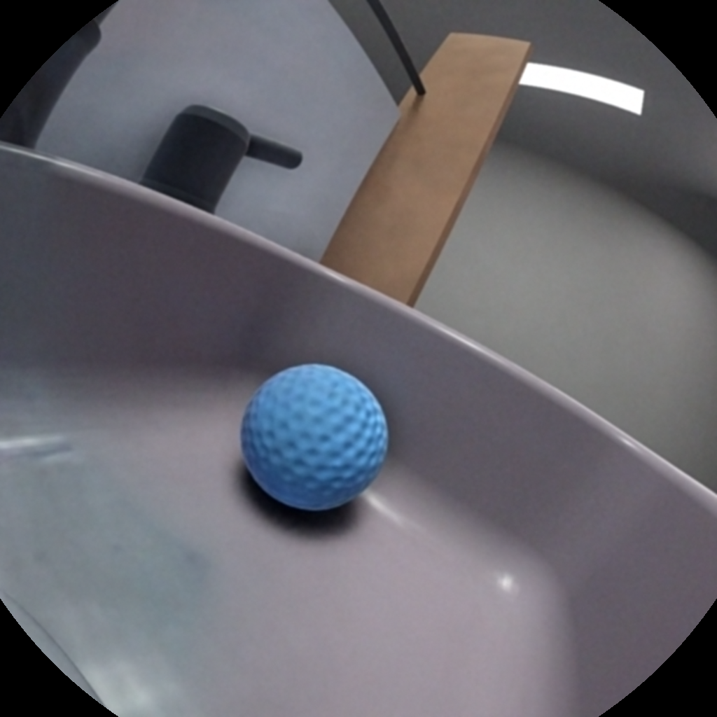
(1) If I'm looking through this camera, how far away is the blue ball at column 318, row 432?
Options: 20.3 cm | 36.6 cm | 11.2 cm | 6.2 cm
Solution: 6.2 cm
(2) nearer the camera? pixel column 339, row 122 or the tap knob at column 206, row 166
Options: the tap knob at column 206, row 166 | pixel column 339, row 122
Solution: the tap knob at column 206, row 166
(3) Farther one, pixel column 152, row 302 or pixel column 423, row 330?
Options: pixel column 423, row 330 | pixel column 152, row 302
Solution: pixel column 423, row 330
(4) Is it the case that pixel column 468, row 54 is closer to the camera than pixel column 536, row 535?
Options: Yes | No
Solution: No
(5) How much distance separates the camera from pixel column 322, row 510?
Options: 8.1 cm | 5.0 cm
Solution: 8.1 cm
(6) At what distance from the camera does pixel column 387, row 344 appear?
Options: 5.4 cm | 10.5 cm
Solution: 10.5 cm
